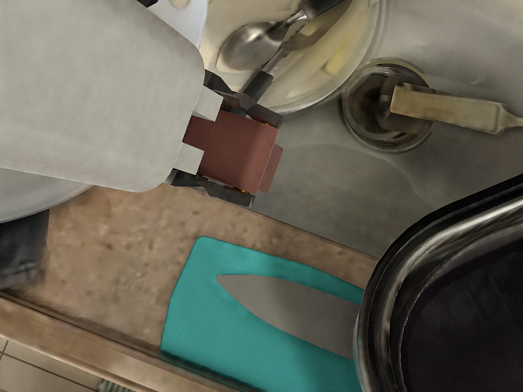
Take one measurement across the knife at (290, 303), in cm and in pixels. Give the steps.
Actual size ≈ 3.1 cm
Opposite edges: (280, 329), (299, 283)
Apparent size = sqrt((299 - 280)^2 + (329 - 283)^2) = 50 px
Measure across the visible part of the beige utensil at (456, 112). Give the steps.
Actual size ≈ 2.8 cm
Opposite edges: (454, 124), (461, 94)
Apparent size = sqrt((461 - 454)^2 + (124 - 94)^2) = 31 px
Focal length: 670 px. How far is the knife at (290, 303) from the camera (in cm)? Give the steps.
Depth = focal length * actual size / apparent size = 670 * 3.1 / 50 = 41.5 cm
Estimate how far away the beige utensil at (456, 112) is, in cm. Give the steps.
Depth = focal length * actual size / apparent size = 670 * 2.8 / 31 = 60.5 cm
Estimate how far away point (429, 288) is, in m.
0.392
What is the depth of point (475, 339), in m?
0.388
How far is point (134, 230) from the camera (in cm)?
43.1
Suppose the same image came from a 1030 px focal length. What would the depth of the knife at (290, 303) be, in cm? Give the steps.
Depth = focal length * actual size / apparent size = 1030 * 3.1 / 50 = 63.9 cm
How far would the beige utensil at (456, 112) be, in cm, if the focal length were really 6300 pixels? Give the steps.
Depth = focal length * actual size / apparent size = 6300 * 2.8 / 31 = 569.0 cm
